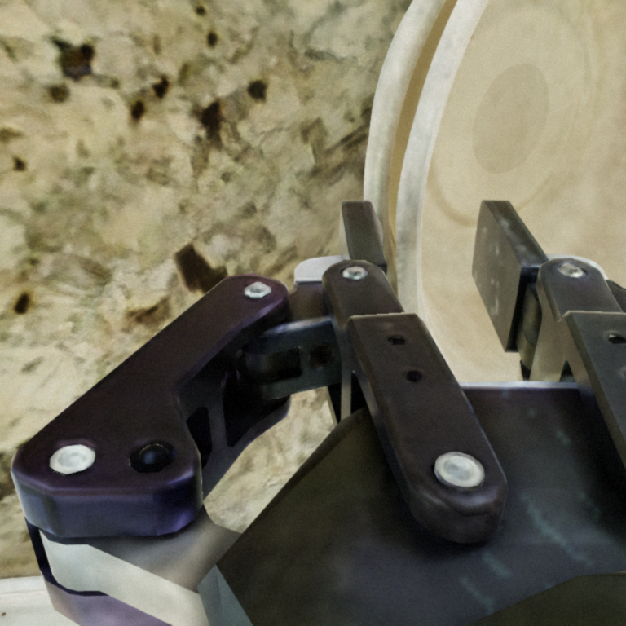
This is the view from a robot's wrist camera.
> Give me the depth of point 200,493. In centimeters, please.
Looks like 8.6 cm.
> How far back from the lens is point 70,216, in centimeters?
It's about 21.2 cm away.
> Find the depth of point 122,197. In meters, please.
Estimated at 0.218 m.
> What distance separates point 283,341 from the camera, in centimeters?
About 12.2 cm from the camera.
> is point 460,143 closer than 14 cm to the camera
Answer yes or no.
no
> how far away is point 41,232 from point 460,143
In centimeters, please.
The distance is about 15.3 cm.
